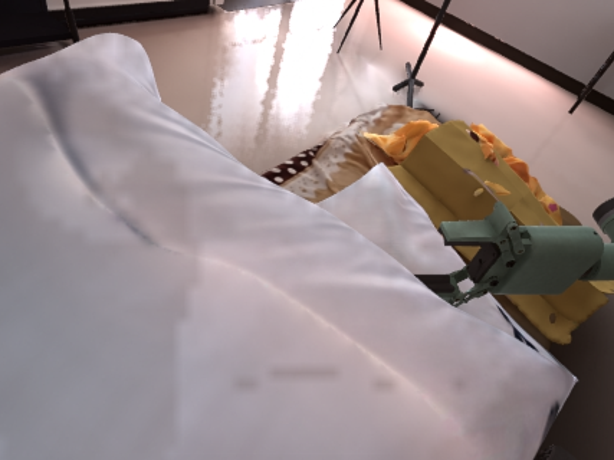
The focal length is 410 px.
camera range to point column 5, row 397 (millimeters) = 209
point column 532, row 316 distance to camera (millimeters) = 1096
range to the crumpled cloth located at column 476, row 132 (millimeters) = 1338
